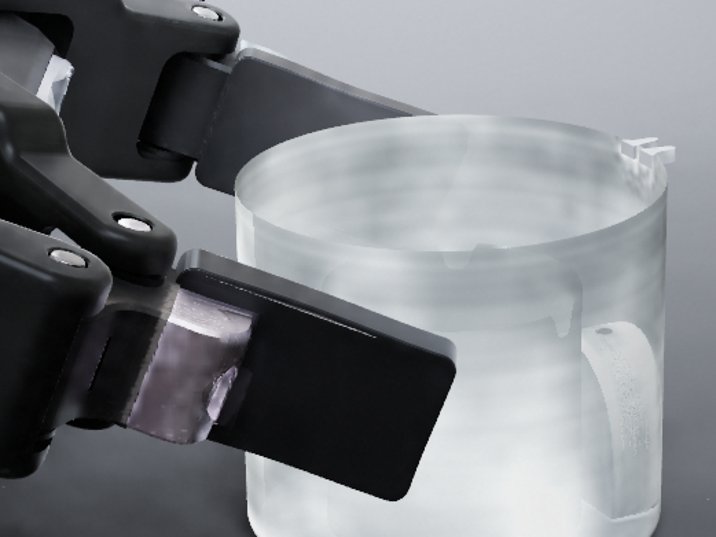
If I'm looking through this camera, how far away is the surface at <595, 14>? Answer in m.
~0.73 m.
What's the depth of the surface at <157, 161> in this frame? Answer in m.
~0.51 m.
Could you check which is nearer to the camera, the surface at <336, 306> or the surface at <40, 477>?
The surface at <336, 306>.
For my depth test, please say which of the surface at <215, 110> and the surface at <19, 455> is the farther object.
The surface at <215, 110>.
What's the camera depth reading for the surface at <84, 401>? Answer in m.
~0.41 m.
